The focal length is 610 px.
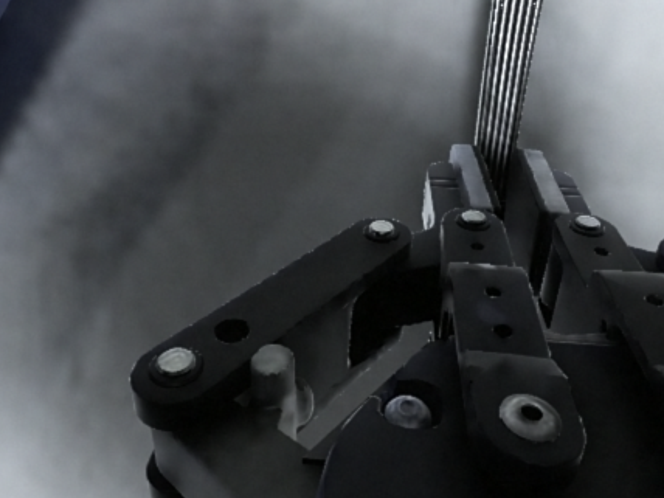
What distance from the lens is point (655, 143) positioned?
0.561ft

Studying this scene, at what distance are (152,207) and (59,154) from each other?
3.2 centimetres

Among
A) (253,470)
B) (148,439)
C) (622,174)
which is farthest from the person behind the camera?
(148,439)

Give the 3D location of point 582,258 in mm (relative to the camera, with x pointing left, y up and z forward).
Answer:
(-46, -1, 112)

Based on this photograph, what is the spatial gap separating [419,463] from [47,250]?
161 mm

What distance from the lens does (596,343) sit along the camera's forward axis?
9.4 centimetres

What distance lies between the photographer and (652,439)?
0.252 feet

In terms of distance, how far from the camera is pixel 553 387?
74 millimetres

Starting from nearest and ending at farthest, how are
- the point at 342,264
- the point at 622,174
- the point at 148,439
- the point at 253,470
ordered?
the point at 253,470, the point at 342,264, the point at 622,174, the point at 148,439

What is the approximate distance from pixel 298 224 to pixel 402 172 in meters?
0.035

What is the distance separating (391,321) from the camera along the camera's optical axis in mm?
121

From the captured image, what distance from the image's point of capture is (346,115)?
17.6 cm

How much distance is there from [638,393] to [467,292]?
2.6 centimetres

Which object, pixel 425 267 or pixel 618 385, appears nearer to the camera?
pixel 618 385

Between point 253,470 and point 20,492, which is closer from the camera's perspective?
point 253,470

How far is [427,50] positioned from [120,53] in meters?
0.089

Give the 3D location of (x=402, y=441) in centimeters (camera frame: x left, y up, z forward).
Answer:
(-0.9, -2.3, 7.6)

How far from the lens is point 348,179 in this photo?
18.2cm

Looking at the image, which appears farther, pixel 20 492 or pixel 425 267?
pixel 20 492

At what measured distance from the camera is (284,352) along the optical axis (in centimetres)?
8.8

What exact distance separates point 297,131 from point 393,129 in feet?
0.093

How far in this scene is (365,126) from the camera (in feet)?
0.579

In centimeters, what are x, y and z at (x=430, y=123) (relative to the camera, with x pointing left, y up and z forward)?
(-2.9, 3.7, 17.5)
